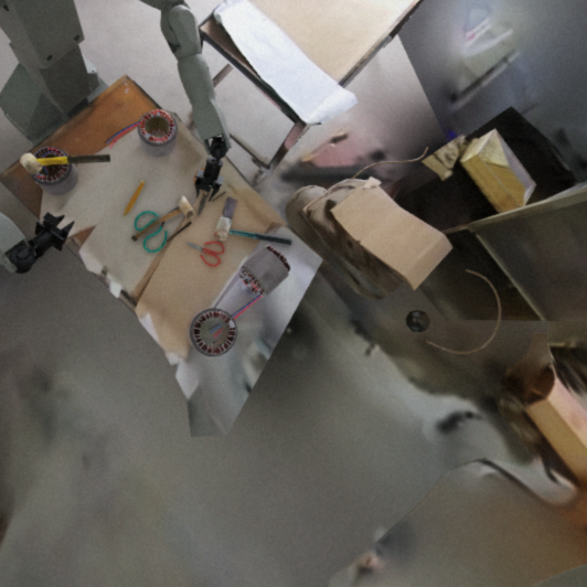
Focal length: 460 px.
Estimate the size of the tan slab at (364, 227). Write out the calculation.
Real span ≈ 64.1 cm
Edges: (326, 189), (420, 283)
Span in pixels = √((420 - 326)² + (283 - 189)²) = 133 px
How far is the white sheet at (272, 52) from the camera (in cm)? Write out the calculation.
Real span ≈ 69.4 cm
Edges: (221, 1), (336, 115)
Span in pixels = √((336 - 221)² + (115 - 1)²) = 162 px
Distance = focal length × real span / span in pixels = 460 × 69.4 / 162 = 197.1 cm
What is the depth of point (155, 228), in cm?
174.0
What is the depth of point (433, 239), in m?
2.005
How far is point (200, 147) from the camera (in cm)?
182.7
